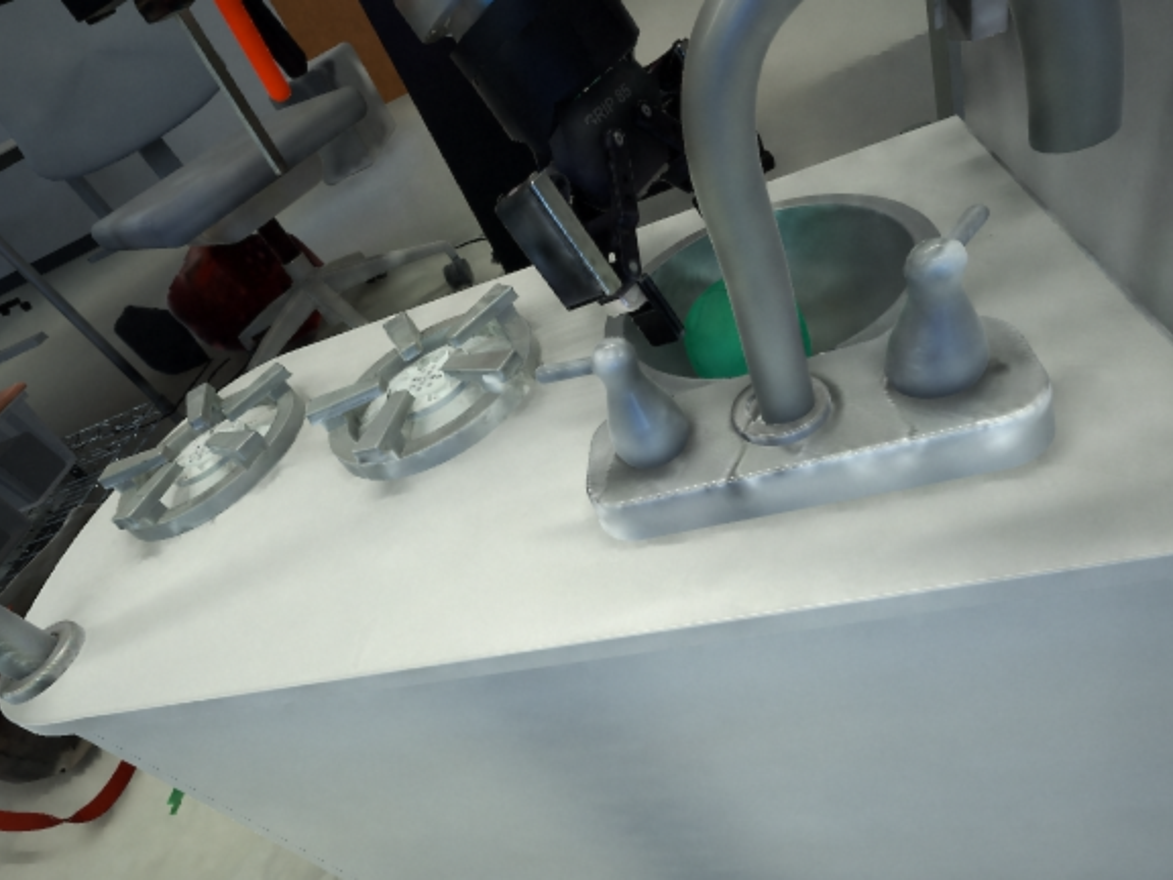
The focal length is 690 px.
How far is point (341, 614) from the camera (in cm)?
29.3
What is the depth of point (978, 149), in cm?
35.0
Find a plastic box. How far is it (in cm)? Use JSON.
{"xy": [17, 436], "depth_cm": 137.3}
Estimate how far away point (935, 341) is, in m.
0.209
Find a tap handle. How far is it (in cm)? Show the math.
Position in the image: (945, 343)
Edges: (936, 236), (936, 397)
Size in pixels = 397 - 236 = 161 px
Real size ~ 5.1 cm
Distance = focal length * real size / size in pixels = 690 * 5.1 / 161 = 21.9 cm
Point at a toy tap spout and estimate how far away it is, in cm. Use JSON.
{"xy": [750, 31], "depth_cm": 15.7}
